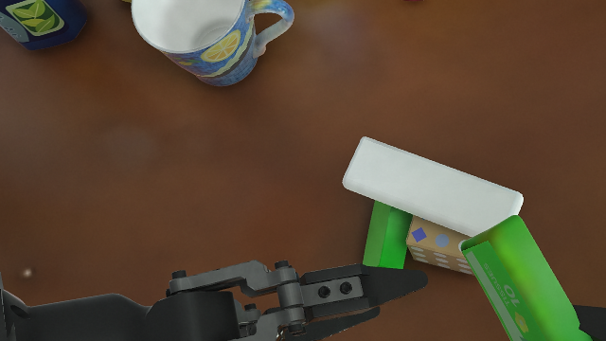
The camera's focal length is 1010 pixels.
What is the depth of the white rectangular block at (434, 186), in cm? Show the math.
Actual span ≈ 4.2 cm
Edges: (423, 217), (442, 164)
Span in pixels = √((442 - 423)² + (217 - 164)²) = 56 px
Depth = focal length × actual span / span in pixels = 1010 × 4.2 / 56 = 75.8 cm
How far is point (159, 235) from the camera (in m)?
0.855
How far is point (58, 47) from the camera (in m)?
0.936
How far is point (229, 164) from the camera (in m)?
0.862
